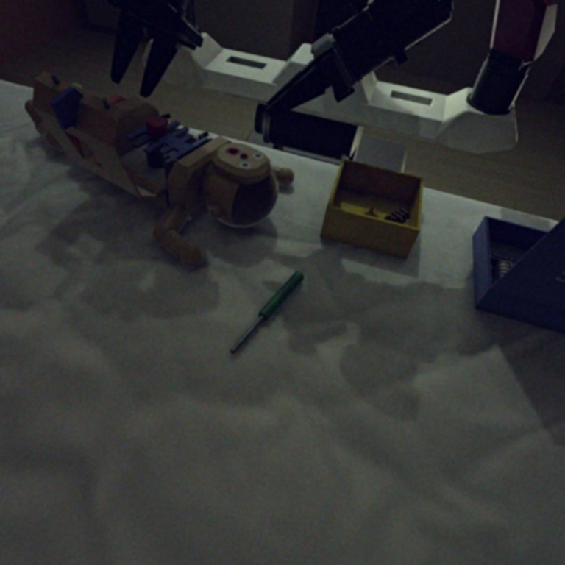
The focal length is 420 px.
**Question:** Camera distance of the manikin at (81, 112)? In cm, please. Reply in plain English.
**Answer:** Approximately 45.5 centimeters.

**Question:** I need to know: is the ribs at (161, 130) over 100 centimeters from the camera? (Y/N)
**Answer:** N

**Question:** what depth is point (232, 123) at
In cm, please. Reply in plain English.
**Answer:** 192.4 centimeters, roughly.

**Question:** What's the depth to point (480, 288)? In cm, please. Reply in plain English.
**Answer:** Around 54.6 centimeters.

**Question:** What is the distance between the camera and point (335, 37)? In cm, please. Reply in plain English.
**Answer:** Its depth is about 43.3 centimeters.

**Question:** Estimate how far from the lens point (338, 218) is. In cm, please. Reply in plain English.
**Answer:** 57.3 centimeters.

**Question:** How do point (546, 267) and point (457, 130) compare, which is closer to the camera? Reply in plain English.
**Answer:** Point (546, 267) is closer.

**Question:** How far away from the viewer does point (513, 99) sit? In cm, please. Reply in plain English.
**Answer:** Depth: 78.8 centimeters.

